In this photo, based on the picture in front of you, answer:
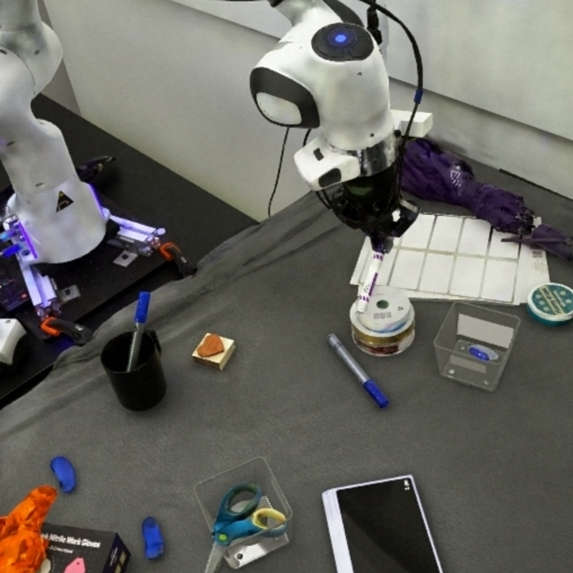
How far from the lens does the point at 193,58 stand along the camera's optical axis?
2.099m

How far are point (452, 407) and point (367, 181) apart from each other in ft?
1.175

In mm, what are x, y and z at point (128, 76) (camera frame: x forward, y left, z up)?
(2483, 542, 721)

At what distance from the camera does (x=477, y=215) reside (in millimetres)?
1358

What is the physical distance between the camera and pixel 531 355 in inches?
44.33

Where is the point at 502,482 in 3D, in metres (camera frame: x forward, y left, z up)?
(0.980, -0.281, -0.255)

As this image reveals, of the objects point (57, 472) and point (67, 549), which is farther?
point (57, 472)

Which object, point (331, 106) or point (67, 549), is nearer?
point (331, 106)

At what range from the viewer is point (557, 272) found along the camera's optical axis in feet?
4.086

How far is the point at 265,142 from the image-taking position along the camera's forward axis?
2059mm

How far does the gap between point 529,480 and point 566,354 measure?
23.3cm

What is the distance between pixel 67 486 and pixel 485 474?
0.576 metres

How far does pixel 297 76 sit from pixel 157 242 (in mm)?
604

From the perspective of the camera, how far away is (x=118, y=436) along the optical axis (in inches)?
43.20

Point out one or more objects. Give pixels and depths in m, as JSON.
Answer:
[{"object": "scissors", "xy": [231, 530], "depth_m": 0.886}, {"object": "orange glove", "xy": [5, 537], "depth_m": 0.884}, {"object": "clear plastic container", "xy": [477, 331], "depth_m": 1.131}]

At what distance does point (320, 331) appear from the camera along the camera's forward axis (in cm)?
120.9

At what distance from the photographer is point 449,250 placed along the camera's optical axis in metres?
1.312

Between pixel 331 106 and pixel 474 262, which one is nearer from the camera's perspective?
pixel 331 106
